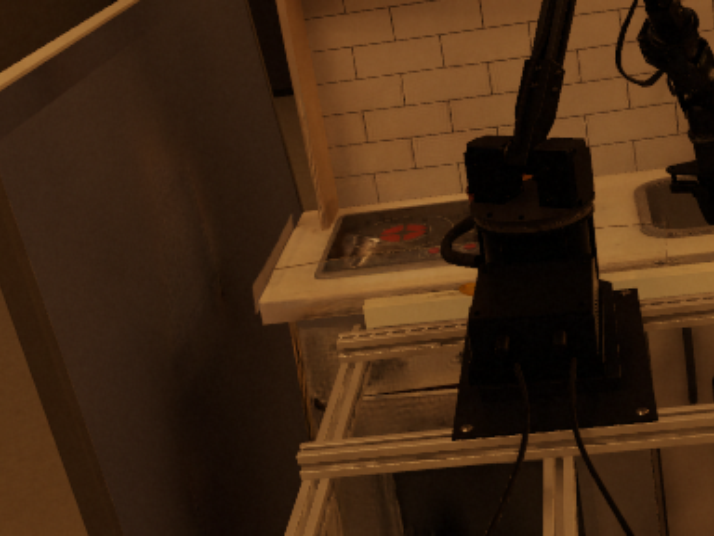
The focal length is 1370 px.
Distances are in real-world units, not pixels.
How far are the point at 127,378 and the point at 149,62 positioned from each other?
43.4 centimetres

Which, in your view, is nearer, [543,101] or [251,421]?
[543,101]

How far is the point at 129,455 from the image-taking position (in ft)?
4.477

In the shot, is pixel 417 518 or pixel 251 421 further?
pixel 251 421

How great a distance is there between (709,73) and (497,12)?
0.281 metres

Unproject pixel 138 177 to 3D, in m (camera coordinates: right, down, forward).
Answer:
(-0.244, -0.101, 1.532)

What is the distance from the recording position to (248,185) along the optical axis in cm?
196.4

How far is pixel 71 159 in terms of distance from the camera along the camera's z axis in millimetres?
1358

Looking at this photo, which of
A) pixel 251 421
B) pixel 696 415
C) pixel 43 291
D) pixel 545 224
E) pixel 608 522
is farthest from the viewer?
pixel 251 421

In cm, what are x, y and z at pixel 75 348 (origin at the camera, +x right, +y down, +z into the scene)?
(-26.3, 7.6, 128.5)

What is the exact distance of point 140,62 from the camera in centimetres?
160.8

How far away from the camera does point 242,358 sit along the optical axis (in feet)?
5.868

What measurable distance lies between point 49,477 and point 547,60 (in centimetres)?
180.9

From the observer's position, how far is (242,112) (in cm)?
200.5

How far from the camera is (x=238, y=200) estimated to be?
1904 mm

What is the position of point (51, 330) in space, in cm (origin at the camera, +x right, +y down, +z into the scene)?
(-27.5, 5.6, 123.7)

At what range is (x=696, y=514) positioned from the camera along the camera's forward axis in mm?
1380

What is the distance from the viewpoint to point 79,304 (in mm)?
1312

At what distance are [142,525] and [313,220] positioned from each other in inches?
16.04

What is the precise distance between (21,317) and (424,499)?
0.459 metres

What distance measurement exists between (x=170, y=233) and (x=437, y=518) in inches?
18.22

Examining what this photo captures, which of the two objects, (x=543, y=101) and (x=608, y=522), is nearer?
(x=543, y=101)

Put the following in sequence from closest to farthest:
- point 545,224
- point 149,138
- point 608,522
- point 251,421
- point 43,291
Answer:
point 545,224 < point 43,291 < point 608,522 < point 149,138 < point 251,421
